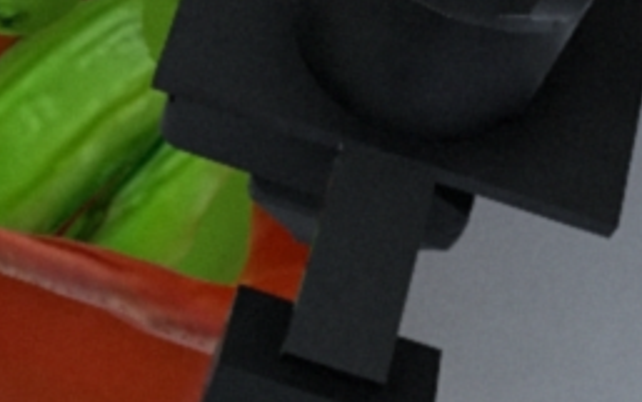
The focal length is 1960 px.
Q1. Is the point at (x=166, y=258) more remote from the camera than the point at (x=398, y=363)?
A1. Yes.

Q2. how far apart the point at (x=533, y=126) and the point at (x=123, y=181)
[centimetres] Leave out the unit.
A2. 18.1

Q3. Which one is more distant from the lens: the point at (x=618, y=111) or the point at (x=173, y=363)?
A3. point at (x=173, y=363)

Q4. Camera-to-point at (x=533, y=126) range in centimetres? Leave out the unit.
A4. 41.9

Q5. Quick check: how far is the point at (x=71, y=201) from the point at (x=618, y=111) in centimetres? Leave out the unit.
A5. 19.2

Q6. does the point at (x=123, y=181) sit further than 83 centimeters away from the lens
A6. No.

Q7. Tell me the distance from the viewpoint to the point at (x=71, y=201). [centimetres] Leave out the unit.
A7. 56.0

